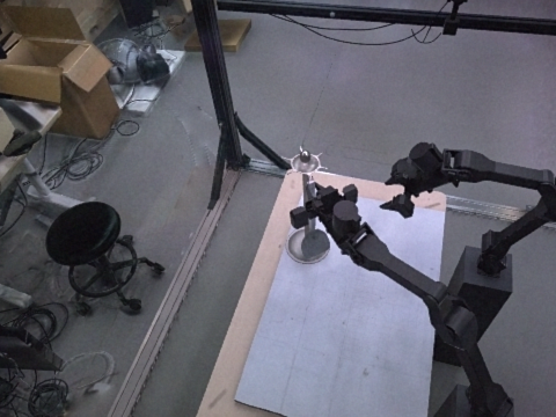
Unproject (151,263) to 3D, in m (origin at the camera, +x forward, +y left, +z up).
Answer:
(2.261, 0.630, -0.273)

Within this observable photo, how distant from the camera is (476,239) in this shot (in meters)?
2.30

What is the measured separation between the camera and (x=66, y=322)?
2151 mm

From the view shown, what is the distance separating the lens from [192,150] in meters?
2.82

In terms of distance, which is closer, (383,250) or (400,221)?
(383,250)

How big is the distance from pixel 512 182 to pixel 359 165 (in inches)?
60.35

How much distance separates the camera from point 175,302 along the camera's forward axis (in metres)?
2.15

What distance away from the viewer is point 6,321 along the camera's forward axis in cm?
217.8

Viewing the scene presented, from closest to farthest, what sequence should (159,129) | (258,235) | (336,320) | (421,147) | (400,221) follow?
(421,147) → (336,320) → (400,221) → (258,235) → (159,129)

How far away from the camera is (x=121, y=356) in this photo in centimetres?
203.9

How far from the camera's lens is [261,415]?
4.117 feet

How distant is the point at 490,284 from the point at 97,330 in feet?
5.51

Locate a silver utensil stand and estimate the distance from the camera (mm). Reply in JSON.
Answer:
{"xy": [304, 167], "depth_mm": 1239}

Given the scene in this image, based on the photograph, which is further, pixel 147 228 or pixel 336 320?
pixel 147 228

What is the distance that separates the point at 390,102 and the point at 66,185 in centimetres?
207.8

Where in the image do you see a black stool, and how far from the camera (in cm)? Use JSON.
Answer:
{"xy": [70, 248], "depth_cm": 188.6}

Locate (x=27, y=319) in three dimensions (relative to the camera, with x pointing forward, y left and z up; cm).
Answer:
(217.9, 120.9, -53.3)

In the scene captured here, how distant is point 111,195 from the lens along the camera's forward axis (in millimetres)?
2636

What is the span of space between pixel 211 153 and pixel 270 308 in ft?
5.12
